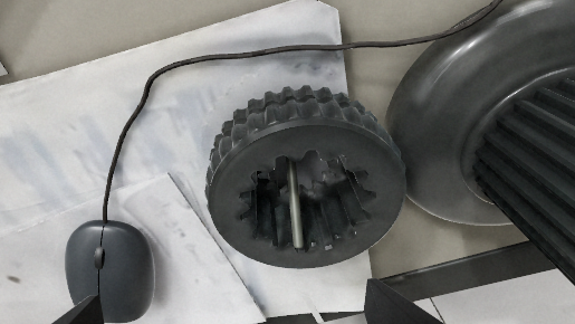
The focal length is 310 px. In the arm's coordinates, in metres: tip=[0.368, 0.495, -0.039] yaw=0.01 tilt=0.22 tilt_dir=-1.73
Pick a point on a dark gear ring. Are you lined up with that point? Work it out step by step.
Dark gear ring: at (362, 213)
Spot straight below the gripper: (238, 198)
Error right in the image ≈ 0.062 m
Error up in the image ≈ -0.014 m
Image right, in the arm's axes = (cos(yaw), sin(yaw)) = (cos(0.01), sin(0.01)) = (1.000, 0.010)
Image up, in the arm's axes = (-sin(yaw), cos(yaw)) = (-0.010, 1.000)
Move = error right × image right + error up × image up = 0.062 × (1.000, 0.010) + (-0.014) × (-0.010, 1.000) = (0.062, -0.013) m
New position = tip + move = (0.368, 0.495) + (0.062, -0.013) = (0.430, 0.482) m
Length of the move = √(0.062² + (-0.013)²) = 0.063 m
Lined up (within 0.02 m)? 0.063 ≥ 0.02, so no
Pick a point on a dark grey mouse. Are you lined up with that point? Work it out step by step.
Dark grey mouse: at (102, 253)
Spot straight below the gripper: (238, 198)
Error right in the image ≈ -0.084 m
Error up in the image ≈ -0.056 m
Image right, in the arm's axes = (cos(yaw), sin(yaw)) = (cos(0.01), sin(0.01)) = (1.000, 0.010)
Image up, in the arm's axes = (-sin(yaw), cos(yaw)) = (-0.010, 1.000)
Move = error right × image right + error up × image up = -0.084 × (1.000, 0.010) + (-0.056) × (-0.010, 1.000) = (-0.083, -0.057) m
New position = tip + move = (0.368, 0.495) + (-0.083, -0.057) = (0.285, 0.438) m
Length of the move = √((-0.083)² + (-0.057)²) = 0.101 m
Lined up (within 0.02 m)? 0.101 ≥ 0.02, so no
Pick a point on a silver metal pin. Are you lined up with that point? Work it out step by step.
Silver metal pin: at (293, 202)
Spot straight below the gripper: (238, 198)
Error right in the image ≈ 0.027 m
Error up in the image ≈ -0.011 m
Image right, in the arm's axes = (cos(yaw), sin(yaw)) = (cos(0.01), sin(0.01)) = (1.000, 0.010)
Image up, in the arm's axes = (-sin(yaw), cos(yaw)) = (-0.010, 1.000)
Move = error right × image right + error up × image up = 0.027 × (1.000, 0.010) + (-0.011) × (-0.010, 1.000) = (0.027, -0.011) m
New position = tip + move = (0.368, 0.495) + (0.027, -0.011) = (0.395, 0.484) m
Length of the move = √(0.027² + (-0.011)²) = 0.029 m
Lined up (within 0.02 m)? 0.029 ≥ 0.02, so no
